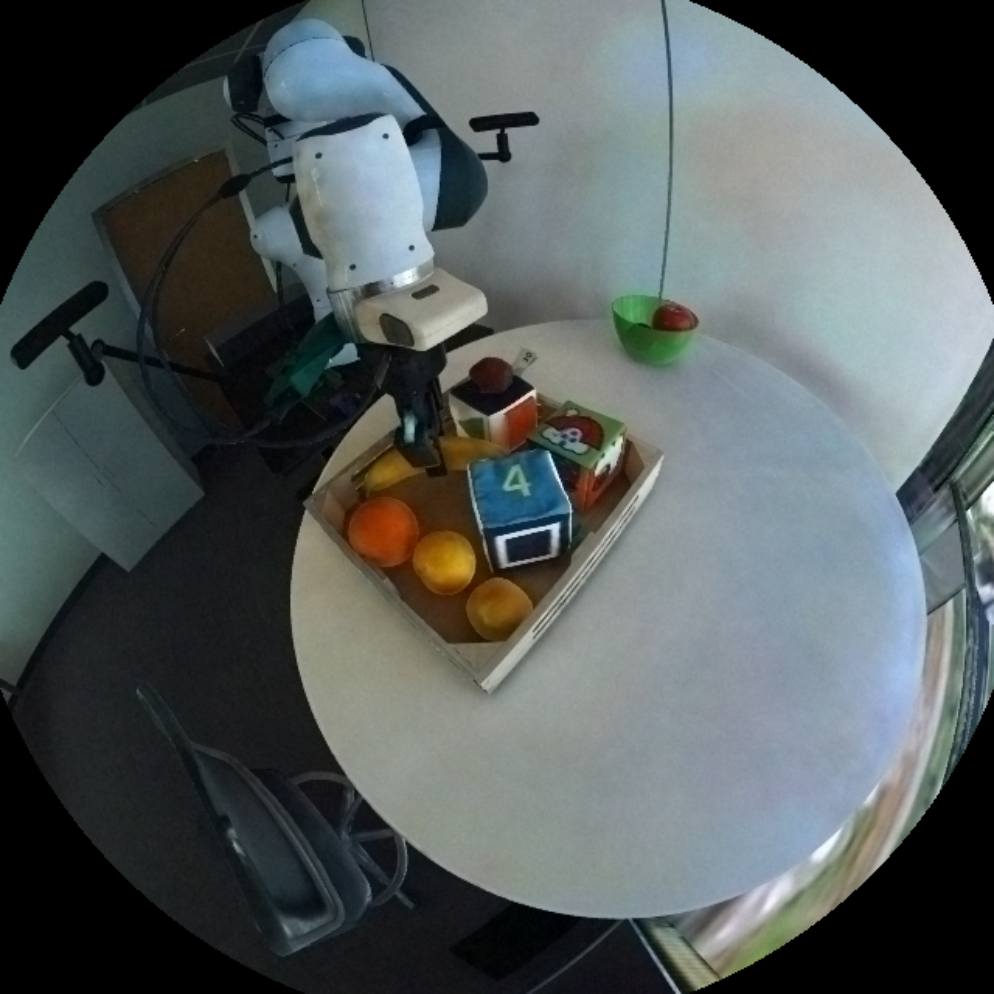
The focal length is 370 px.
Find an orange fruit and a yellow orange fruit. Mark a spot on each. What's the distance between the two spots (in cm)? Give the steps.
Orange fruit: pixel (390, 521), depth ≈ 33.0 cm
Yellow orange fruit: pixel (438, 564), depth ≈ 31.2 cm
Gap in the image plane ≈ 6.0 cm
Depth gap = 33.0 - 31.2 = 1.8 cm
Total distance = √(gap in the image plane² + depth gap²) = √(6.0² + 1.8²) = 6.3 cm
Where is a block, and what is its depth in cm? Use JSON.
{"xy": [527, 524], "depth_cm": 29.9}
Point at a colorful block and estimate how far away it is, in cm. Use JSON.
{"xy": [590, 460], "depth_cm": 33.3}
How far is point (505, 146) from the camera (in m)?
0.611
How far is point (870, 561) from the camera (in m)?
0.297
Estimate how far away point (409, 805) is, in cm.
23.0
